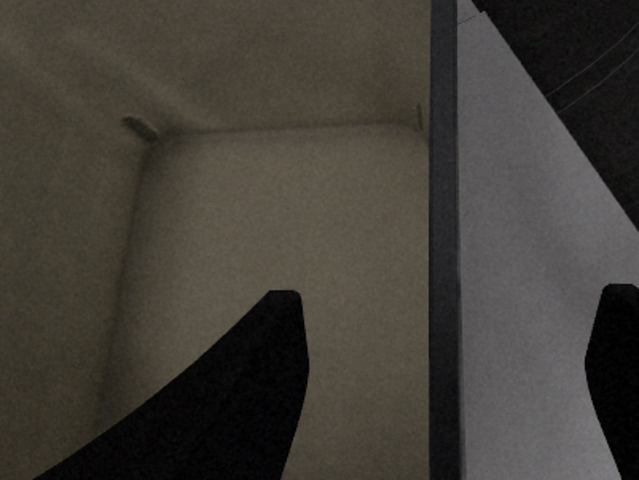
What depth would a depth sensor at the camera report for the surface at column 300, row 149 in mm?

386

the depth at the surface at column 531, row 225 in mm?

324

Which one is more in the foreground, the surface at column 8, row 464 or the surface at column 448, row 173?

surface at column 448, row 173

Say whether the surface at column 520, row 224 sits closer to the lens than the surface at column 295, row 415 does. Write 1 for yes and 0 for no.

0

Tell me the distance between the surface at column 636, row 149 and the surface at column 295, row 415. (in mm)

1203

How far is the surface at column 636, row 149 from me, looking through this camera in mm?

1028

